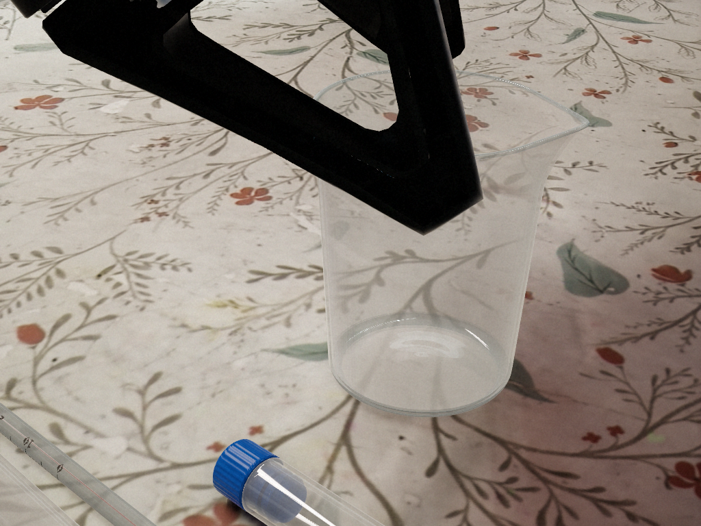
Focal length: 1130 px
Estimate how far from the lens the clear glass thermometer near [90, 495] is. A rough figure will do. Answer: 24 centimeters.
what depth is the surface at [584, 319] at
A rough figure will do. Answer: 31 centimeters.
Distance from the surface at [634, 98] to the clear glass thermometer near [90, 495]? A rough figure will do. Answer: 31 centimeters.
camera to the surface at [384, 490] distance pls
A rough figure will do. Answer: 25 centimeters.
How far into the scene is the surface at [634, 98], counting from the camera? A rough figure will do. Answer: 47 centimeters.
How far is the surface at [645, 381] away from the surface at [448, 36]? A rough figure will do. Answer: 10 centimeters.
